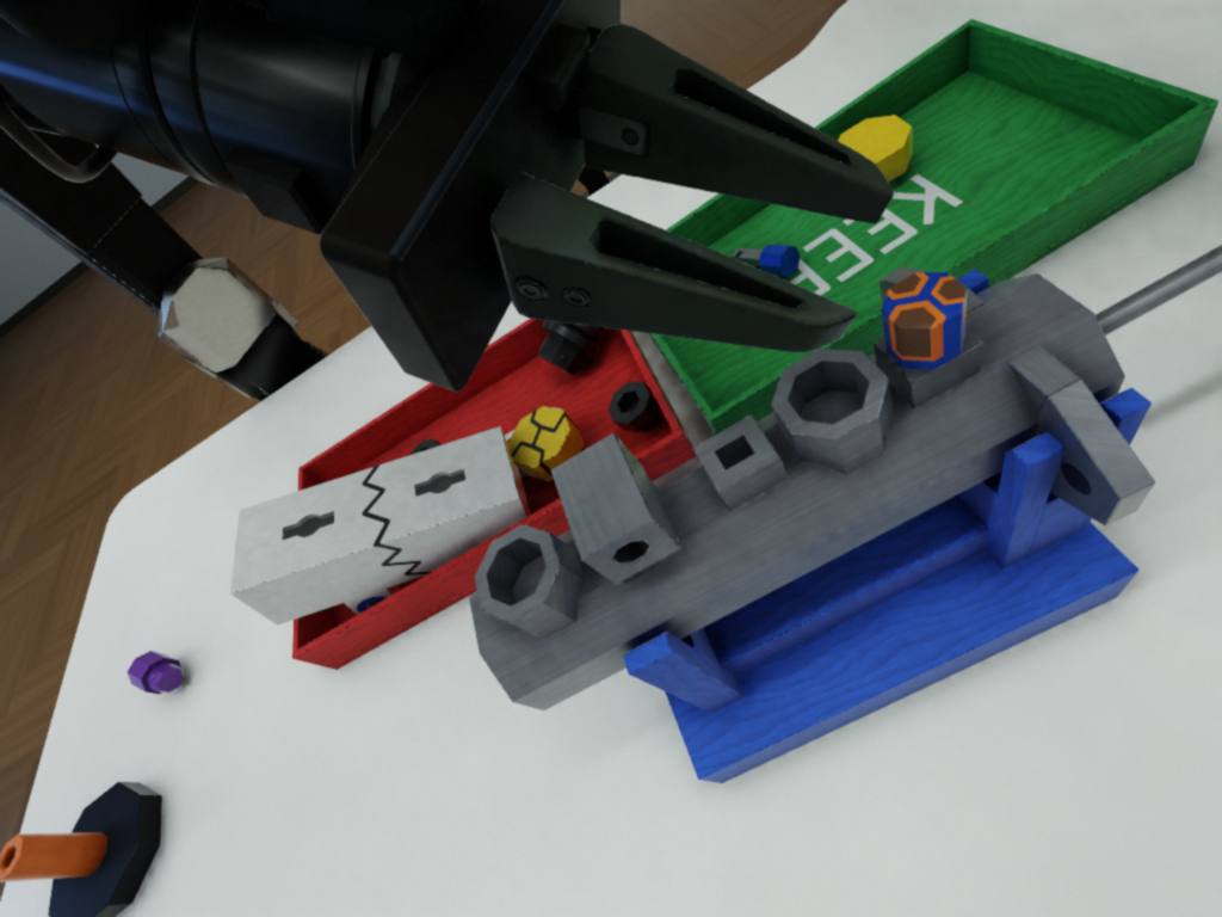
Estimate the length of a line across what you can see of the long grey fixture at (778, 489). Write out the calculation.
Actual size ≈ 17.5 cm
Opposite edges: (477, 589), (1125, 376)
Size in the image = sqrt((1125 - 477)^2 + (589 - 376)^2) = 682 px
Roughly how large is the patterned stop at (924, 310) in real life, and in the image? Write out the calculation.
Actual size ≈ 2.2 cm
Opposite edges: (924, 272), (924, 368)
Size in the image = 368 - 272 = 96 px
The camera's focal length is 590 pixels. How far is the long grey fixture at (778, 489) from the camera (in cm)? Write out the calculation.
Distance from the camera = focal length * actual size / size in the image = 590 * 17.5 / 682 = 15.1 cm
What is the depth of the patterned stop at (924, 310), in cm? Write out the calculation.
Distance from the camera = focal length * actual size / size in the image = 590 * 2.2 / 96 = 13.5 cm
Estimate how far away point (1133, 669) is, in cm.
19.8
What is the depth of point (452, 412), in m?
0.414
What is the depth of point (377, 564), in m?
0.302
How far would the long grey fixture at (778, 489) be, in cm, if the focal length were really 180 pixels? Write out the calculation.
Distance from the camera = focal length * actual size / size in the image = 180 * 17.5 / 682 = 4.6 cm
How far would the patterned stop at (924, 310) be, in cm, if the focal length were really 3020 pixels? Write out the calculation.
Distance from the camera = focal length * actual size / size in the image = 3020 * 2.2 / 96 = 69.2 cm
